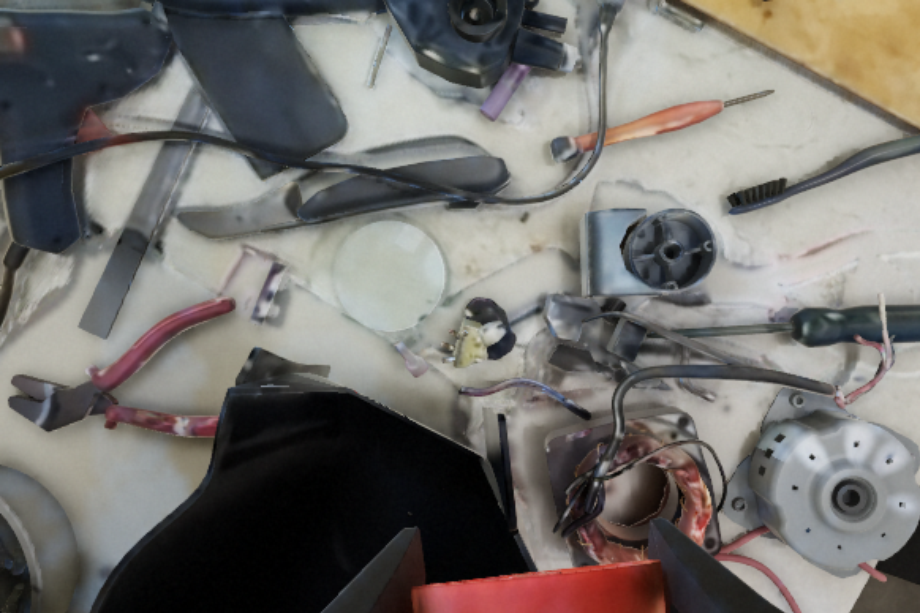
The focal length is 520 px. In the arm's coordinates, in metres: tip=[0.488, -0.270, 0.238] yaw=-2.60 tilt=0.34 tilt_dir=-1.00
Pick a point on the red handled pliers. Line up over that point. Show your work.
Red handled pliers: at (59, 413)
Spot straight below the gripper: (528, 397)
Gap right in the image ≈ -0.257 m
Gap up in the image ≈ 0.005 m (measured in the arm's xy plane; from this camera angle, the point appears below the landing spot)
Image right, in the arm's axes = (cos(yaw), sin(yaw)) = (cos(-2.60), sin(-2.60)) = (-0.857, -0.516)
Image up, in the arm's axes = (-sin(yaw), cos(yaw)) = (0.516, -0.857)
Move = gap right * image right + gap up * image up = -0.257 * (-0.857, -0.516) + 0.005 * (0.516, -0.857) = (0.223, 0.128) m
Target = tip + move = (0.488, -0.270) + (0.223, 0.128) = (0.711, -0.142) m
Length of the move = sqrt(0.223^2 + 0.128^2) = 0.257 m
Already lined up (within 0.02 m)? 0.257 >= 0.02, so no
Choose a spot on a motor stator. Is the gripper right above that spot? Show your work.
Motor stator: at (566, 451)
Spot straight below the gripper: (528, 397)
Gap right in the image ≈ 0.017 m
Gap up in the image ≈ -0.023 m
Image right, in the arm's axes = (cos(yaw), sin(yaw)) = (cos(-2.60), sin(-2.60)) = (-0.857, -0.516)
Image up, in the arm's axes = (-sin(yaw), cos(yaw)) = (0.516, -0.857)
Move = gap right * image right + gap up * image up = 0.017 * (-0.857, -0.516) + (-0.023) * (0.516, -0.857) = (-0.026, 0.011) m
Target = tip + move = (0.488, -0.270) + (-0.026, 0.011) = (0.462, -0.259) m
Length of the move = sqrt((-0.026)^2 + 0.011^2) = 0.028 m
Lined up (within 0.02 m)? 0.028 >= 0.02, so no
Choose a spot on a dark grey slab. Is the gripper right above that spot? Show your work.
Dark grey slab: at (264, 84)
Spot straight below the gripper: (528, 397)
Gap right in the image ≈ -0.134 m
Gap up in the image ≈ 0.176 m
Image right, in the arm's axes = (cos(yaw), sin(yaw)) = (cos(-2.60), sin(-2.60)) = (-0.857, -0.516)
Image up, in the arm's axes = (-sin(yaw), cos(yaw)) = (0.516, -0.857)
Move = gap right * image right + gap up * image up = -0.134 * (-0.857, -0.516) + 0.176 * (0.516, -0.857) = (0.206, -0.082) m
Target = tip + move = (0.488, -0.270) + (0.206, -0.082) = (0.694, -0.352) m
Length of the move = sqrt(0.206^2 + (-0.082)^2) = 0.222 m
Lined up (within 0.02 m)? 0.222 >= 0.02, so no
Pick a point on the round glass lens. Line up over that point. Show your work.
Round glass lens: at (388, 282)
Spot straight below the gripper: (528, 397)
Gap right in the image ≈ -0.073 m
Gap up in the image ≈ 0.066 m
Image right, in the arm's axes = (cos(yaw), sin(yaw)) = (cos(-2.60), sin(-2.60)) = (-0.857, -0.516)
Image up, in the arm's axes = (-sin(yaw), cos(yaw)) = (0.516, -0.857)
Move = gap right * image right + gap up * image up = -0.073 * (-0.857, -0.516) + 0.066 * (0.516, -0.857) = (0.097, -0.019) m
Target = tip + move = (0.488, -0.270) + (0.097, -0.019) = (0.585, -0.289) m
Length of the move = sqrt(0.097^2 + (-0.019)^2) = 0.099 m
Already lined up (within 0.02 m)? 0.099 >= 0.02, so no
